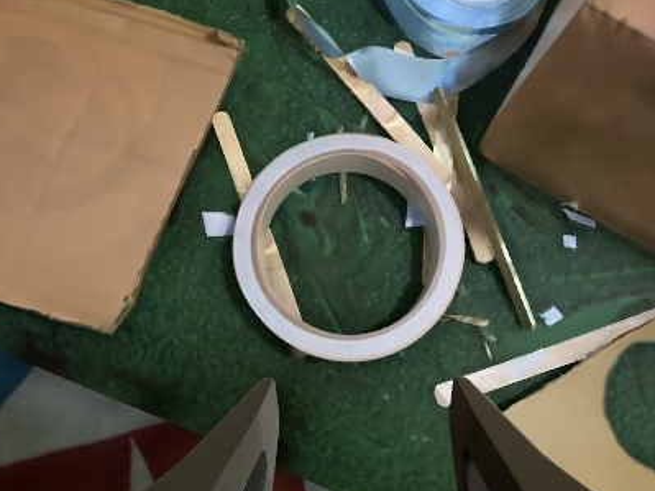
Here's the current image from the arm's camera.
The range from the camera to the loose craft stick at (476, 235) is 21.7 cm.
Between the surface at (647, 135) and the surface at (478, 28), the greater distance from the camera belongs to the surface at (478, 28).
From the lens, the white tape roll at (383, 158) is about 20.6 cm away.
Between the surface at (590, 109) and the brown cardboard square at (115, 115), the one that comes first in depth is the surface at (590, 109).
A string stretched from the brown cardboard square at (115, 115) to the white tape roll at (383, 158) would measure 12.4 cm.
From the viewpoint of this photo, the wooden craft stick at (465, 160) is 21.5 cm away.
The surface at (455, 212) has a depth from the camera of 20.0 cm.
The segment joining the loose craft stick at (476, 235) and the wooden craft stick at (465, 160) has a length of 3.6 cm.
